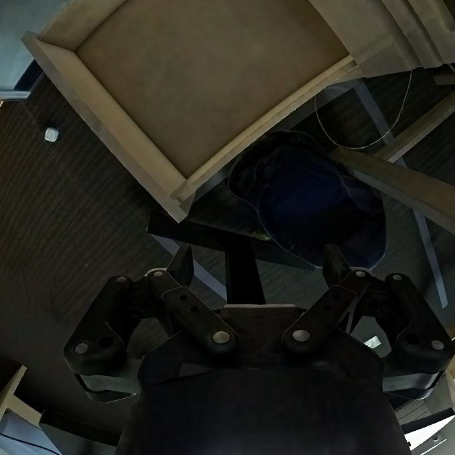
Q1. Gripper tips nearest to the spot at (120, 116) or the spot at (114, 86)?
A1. the spot at (120, 116)

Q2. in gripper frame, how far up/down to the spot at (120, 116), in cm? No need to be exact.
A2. 12 centimetres up

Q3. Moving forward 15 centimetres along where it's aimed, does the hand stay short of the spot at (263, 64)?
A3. yes

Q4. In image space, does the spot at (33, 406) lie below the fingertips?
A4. yes

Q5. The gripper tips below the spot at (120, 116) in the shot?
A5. yes

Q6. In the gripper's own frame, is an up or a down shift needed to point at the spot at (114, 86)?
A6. up

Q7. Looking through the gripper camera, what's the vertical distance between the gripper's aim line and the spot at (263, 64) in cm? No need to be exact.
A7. 20 centimetres up

